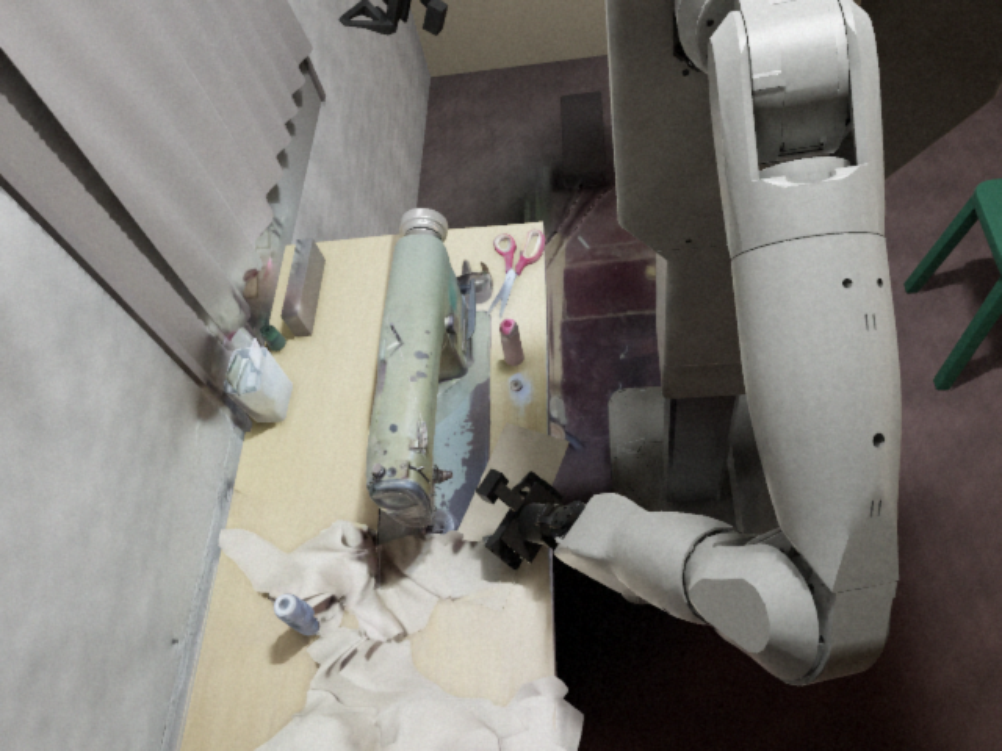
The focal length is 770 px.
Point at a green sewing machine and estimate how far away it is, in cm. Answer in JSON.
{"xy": [418, 406], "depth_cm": 112.1}
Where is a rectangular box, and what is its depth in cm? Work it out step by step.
Position in the image: (299, 313)
Endpoints: (294, 336), (312, 237)
Size in pixels = √((312 − 294)² + (336 − 237)²) = 101 px
Physical size ≈ 20.3 cm
Depth = focal length × physical size ÷ size in pixels = 770 × 20.3 ÷ 101 = 154.8 cm
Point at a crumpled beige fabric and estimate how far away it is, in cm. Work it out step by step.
Position in the image: (390, 573)
Endpoints: (247, 575), (478, 598)
Size in pixels = √((478 − 247)² + (598 − 575)²) = 232 px
Physical size ≈ 38.6 cm
Depth = focal length × physical size ÷ size in pixels = 770 × 38.6 ÷ 232 = 128.1 cm
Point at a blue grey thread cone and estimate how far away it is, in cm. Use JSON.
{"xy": [288, 609], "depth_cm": 110.2}
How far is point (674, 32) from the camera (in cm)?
73.0
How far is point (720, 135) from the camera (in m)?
0.606
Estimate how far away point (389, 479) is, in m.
1.051
